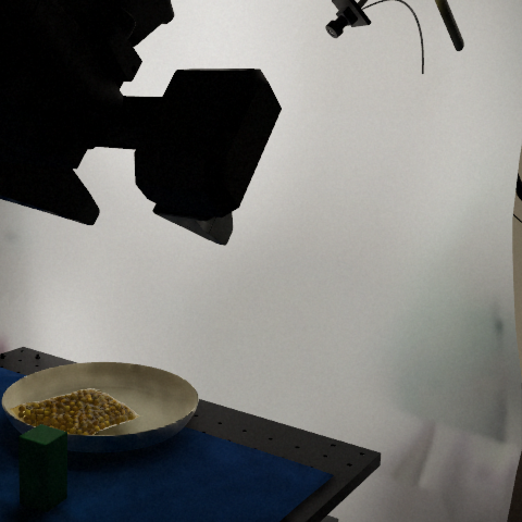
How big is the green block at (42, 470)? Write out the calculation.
Physical size ≈ 6.8 cm
Opposite edges: (42, 424), (42, 510)
Size in the image = 510 − 424 = 86 px
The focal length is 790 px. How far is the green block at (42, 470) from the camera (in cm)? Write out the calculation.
Depth = focal length × physical size / size in the image = 790 × 6.8 / 86 = 62.5 cm
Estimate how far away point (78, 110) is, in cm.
32.7
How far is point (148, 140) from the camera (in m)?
0.316
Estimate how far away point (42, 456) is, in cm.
62.3
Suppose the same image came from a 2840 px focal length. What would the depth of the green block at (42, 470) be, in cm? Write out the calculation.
Depth = focal length × physical size / size in the image = 2840 × 6.8 / 86 = 224.6 cm
